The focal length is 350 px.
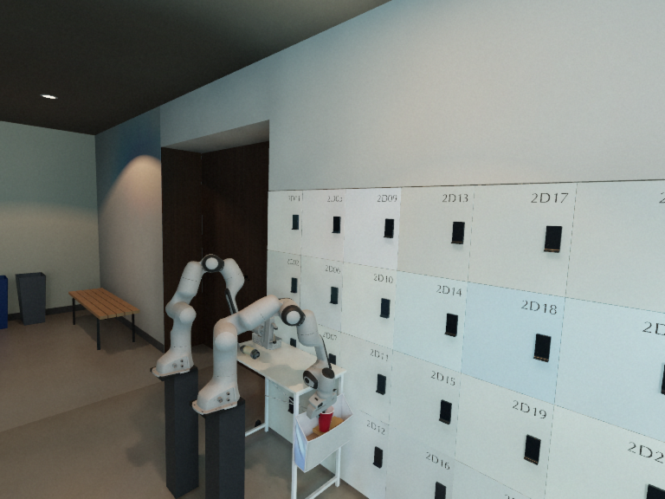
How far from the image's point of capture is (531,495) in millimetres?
1485

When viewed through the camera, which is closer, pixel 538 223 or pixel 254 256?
pixel 538 223

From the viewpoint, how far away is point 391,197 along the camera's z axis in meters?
1.88

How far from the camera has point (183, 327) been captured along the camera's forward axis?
2004 mm

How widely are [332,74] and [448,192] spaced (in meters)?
1.06

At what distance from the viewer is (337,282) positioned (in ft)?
7.16

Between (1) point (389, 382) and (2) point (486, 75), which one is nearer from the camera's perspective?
(2) point (486, 75)

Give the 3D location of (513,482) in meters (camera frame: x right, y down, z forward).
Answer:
(0.785, 1.010, 1.530)

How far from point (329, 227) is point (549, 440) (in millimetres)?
1492

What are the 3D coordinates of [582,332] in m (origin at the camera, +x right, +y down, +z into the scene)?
(0.941, 0.311, 1.332)

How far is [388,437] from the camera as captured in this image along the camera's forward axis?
198.2cm

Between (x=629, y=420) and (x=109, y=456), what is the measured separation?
293.3 cm

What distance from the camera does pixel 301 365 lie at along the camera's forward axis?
2193 mm

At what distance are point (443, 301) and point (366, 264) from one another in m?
0.49

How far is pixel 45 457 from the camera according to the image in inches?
93.79

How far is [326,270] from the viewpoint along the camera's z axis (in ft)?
7.34

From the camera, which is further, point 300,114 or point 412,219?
point 300,114
